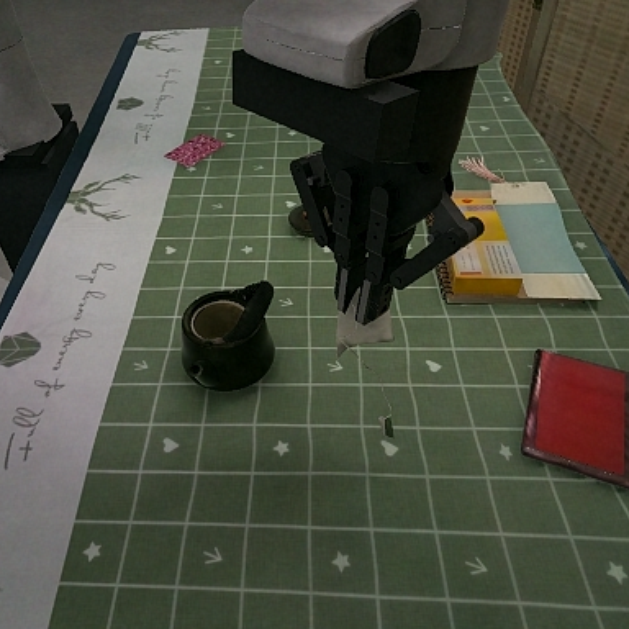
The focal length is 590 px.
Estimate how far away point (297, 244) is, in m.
0.725
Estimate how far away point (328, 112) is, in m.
0.254
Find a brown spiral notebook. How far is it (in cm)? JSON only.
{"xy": [466, 300], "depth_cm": 63.3}
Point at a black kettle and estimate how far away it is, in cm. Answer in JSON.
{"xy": [235, 364], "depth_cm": 54.2}
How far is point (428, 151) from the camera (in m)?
0.298
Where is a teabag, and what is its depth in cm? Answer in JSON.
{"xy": [371, 333], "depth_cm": 40.9}
